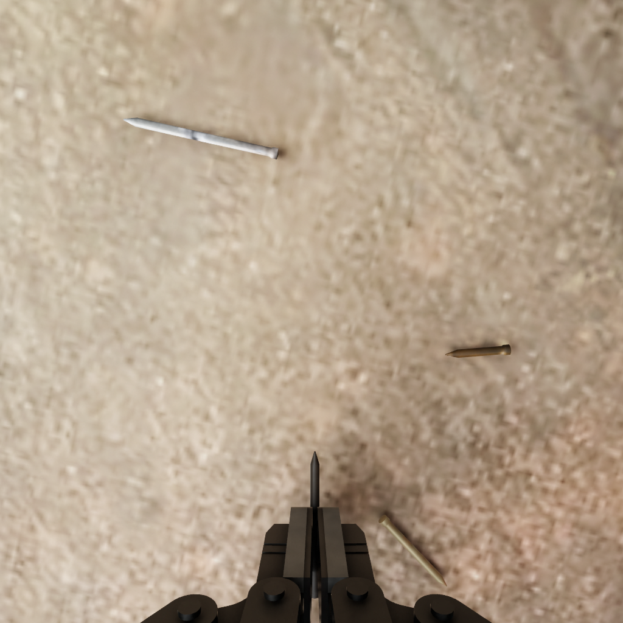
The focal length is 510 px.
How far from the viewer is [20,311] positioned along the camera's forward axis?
167mm

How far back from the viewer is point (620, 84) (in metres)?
0.162

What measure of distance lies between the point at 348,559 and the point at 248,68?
0.147m

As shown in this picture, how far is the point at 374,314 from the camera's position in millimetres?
169

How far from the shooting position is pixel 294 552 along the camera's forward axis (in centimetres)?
13.5

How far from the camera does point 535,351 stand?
0.563ft

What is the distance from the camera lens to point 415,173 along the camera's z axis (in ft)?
0.538

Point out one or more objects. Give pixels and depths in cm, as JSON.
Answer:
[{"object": "steel nail", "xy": [135, 121], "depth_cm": 15.7}, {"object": "metal nail", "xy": [403, 539], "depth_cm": 17.4}]

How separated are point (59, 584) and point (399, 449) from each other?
127mm

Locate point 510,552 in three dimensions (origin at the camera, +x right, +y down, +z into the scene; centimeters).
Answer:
(7.0, 8.4, 17.9)

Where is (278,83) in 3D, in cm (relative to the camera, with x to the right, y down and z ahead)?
(-1.0, -7.1, 16.0)

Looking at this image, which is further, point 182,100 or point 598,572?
point 598,572

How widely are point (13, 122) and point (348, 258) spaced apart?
0.370ft

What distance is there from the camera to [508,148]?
0.536ft

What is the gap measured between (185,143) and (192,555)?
0.139m

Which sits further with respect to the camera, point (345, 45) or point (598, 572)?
point (598, 572)

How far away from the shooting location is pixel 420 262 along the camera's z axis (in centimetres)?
16.7
